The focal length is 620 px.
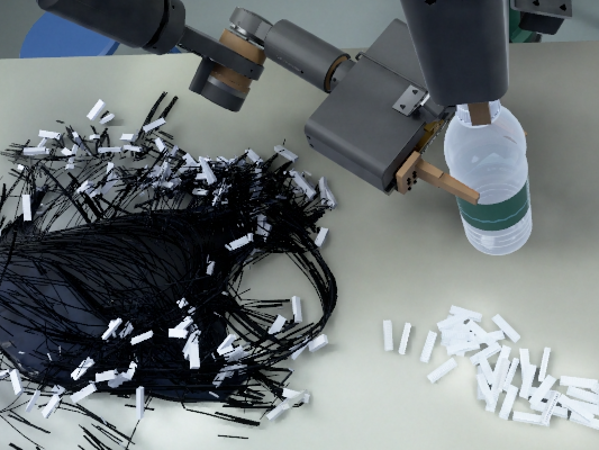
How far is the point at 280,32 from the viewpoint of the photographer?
1.983 ft

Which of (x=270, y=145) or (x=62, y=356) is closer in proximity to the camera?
(x=62, y=356)

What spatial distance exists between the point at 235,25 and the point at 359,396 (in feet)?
1.302

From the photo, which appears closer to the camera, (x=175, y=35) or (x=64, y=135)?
(x=175, y=35)

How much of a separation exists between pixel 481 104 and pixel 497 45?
9.8 centimetres

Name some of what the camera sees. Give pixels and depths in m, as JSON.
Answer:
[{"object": "loose white connector", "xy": [570, 390], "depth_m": 0.553}, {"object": "clear plastic water bottle", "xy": [496, 209], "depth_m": 0.548}]

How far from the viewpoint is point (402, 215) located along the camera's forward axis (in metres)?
0.694

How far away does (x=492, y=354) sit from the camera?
594mm

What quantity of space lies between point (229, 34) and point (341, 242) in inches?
9.96

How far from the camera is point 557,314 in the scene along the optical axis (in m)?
0.590

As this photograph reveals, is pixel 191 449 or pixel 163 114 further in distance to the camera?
pixel 163 114

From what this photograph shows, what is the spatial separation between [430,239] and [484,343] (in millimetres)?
127

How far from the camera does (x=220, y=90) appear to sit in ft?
2.079

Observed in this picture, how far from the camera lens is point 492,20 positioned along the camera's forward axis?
29.8cm

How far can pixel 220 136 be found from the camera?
83.9cm

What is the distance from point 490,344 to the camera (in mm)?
590

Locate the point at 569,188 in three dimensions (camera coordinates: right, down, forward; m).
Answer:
(0.280, -0.038, 0.643)

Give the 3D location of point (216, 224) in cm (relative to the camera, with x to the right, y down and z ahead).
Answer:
(-9.8, -0.1, 73.7)
